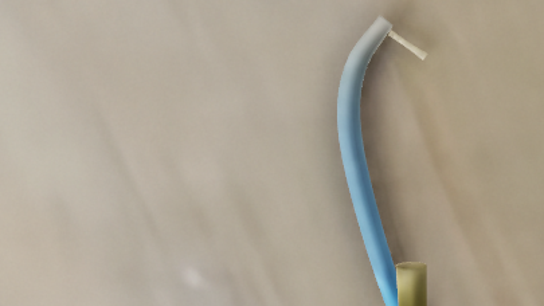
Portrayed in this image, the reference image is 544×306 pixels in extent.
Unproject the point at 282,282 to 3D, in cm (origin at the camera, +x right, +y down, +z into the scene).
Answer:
(0.2, 2.9, 16.4)

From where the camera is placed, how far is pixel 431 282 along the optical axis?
0.527ft

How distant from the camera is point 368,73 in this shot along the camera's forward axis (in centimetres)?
16.2

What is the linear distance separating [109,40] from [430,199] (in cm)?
7.8

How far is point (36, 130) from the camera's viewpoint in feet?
0.555

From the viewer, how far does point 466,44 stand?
160 millimetres

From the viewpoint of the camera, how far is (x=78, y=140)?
0.552ft

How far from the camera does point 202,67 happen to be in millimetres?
166

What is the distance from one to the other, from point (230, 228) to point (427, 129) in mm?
49

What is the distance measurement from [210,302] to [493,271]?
0.063 m

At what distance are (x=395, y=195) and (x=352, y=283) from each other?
0.071 feet

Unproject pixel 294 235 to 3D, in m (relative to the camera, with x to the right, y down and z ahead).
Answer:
(0.005, 0.018, 0.164)

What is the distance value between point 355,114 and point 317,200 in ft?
0.069

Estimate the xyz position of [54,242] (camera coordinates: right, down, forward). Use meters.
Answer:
(-0.047, 0.020, 0.169)

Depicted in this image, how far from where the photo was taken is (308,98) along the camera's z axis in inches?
6.44

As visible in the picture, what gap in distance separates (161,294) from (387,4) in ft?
0.264

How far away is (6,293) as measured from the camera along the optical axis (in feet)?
0.556

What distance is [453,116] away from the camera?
161 millimetres
